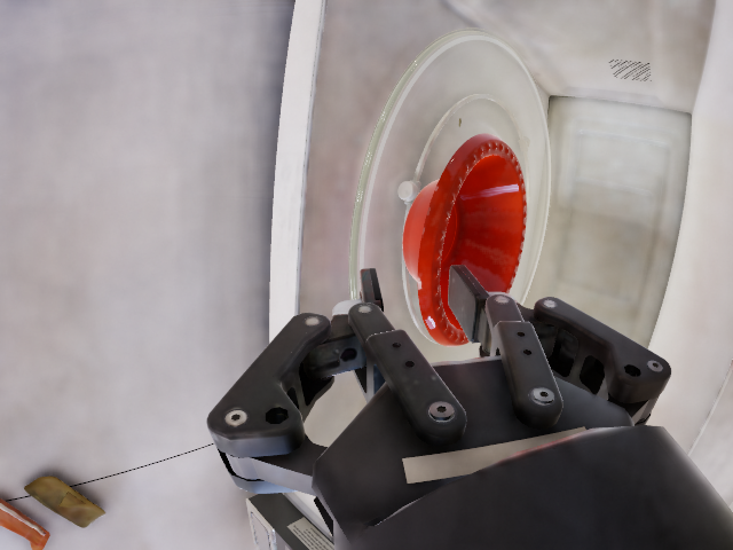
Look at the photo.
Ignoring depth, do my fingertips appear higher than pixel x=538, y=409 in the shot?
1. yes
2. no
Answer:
1.
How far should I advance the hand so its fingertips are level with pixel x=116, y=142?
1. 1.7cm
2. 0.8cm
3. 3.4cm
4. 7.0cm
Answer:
3.
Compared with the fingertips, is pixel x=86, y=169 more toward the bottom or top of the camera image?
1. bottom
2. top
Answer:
2.
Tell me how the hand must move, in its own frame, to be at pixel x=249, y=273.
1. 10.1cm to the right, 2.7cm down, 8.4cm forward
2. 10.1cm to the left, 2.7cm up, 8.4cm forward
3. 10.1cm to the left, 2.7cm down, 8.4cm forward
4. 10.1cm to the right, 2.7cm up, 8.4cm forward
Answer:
3.
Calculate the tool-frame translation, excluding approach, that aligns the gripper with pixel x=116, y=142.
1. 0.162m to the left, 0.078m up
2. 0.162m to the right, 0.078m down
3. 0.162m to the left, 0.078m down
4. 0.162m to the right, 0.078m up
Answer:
1.
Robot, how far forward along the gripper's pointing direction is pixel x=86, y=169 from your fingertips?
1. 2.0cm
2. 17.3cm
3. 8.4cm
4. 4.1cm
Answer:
1.
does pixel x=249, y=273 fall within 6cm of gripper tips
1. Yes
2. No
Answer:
2.
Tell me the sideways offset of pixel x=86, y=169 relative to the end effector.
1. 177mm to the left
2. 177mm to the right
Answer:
1.
